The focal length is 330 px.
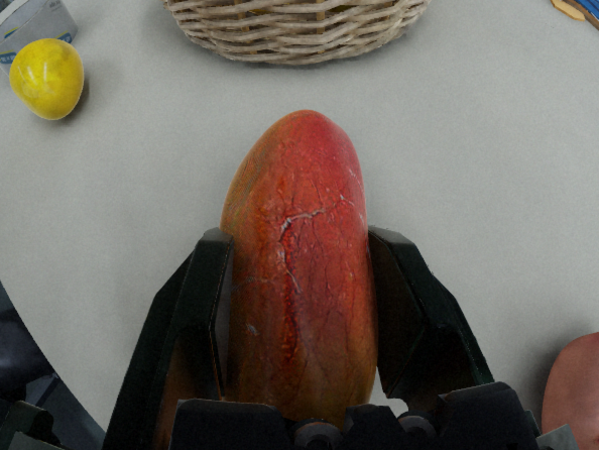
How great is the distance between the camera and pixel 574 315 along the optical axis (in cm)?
11.1

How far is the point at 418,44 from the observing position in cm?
17.4

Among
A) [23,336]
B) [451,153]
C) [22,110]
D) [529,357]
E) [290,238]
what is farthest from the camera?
[23,336]

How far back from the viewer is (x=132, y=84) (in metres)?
0.177

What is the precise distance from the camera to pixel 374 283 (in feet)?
0.276

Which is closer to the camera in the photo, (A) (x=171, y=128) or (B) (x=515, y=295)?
(B) (x=515, y=295)

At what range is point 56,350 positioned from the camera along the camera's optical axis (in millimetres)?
118

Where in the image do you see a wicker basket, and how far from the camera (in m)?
(202, 14), 0.143 m

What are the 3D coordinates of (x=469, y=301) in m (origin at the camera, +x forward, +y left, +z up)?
(0.119, -0.070, -0.032)

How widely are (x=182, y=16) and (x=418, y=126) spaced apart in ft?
0.473

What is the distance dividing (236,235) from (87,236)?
0.110 metres

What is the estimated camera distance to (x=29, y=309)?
0.413ft

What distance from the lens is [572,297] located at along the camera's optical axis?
114mm

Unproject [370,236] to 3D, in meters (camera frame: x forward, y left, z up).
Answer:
(0.089, -0.020, -0.003)

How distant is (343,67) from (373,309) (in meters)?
0.143

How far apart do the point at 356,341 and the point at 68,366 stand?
136 mm

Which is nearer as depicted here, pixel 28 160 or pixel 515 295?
pixel 515 295

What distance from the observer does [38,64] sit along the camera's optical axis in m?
0.128

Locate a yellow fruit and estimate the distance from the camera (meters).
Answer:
(50, 84), 0.136 meters
